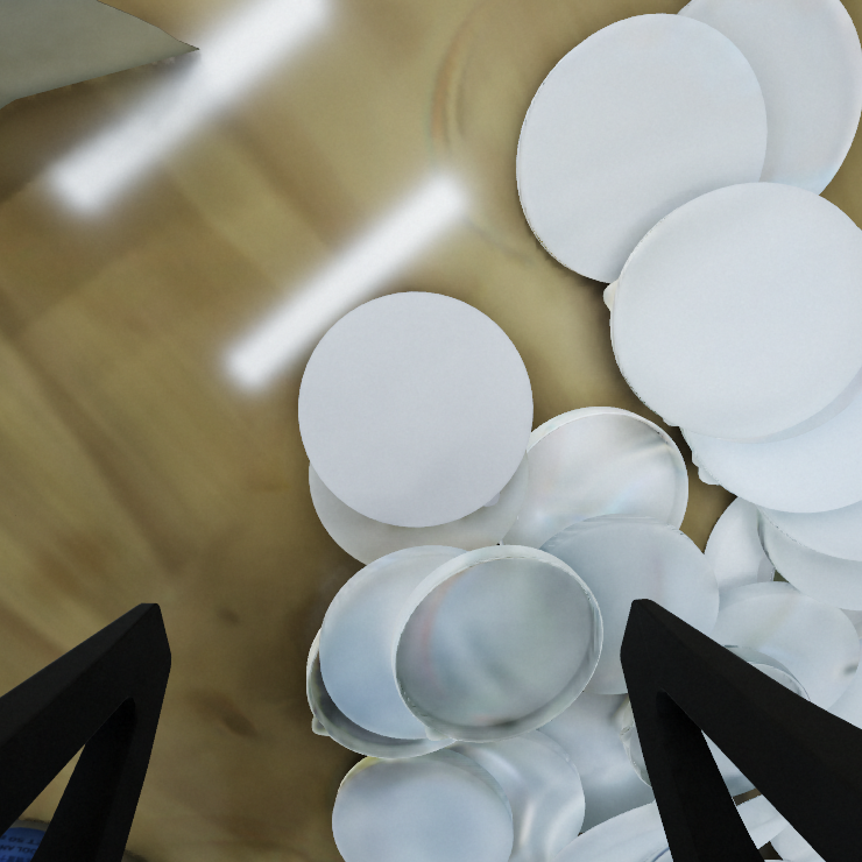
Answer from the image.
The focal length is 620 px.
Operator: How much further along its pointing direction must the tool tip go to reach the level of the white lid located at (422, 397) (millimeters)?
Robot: 52
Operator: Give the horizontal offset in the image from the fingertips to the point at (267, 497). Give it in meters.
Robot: left by 0.033
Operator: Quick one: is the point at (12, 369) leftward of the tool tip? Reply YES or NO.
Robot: YES
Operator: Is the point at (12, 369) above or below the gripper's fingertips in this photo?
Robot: above
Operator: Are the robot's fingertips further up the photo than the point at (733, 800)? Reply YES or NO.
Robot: YES
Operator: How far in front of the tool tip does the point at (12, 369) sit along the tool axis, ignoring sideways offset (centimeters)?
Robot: 5.4
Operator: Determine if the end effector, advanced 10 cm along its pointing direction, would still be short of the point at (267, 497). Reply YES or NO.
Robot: NO
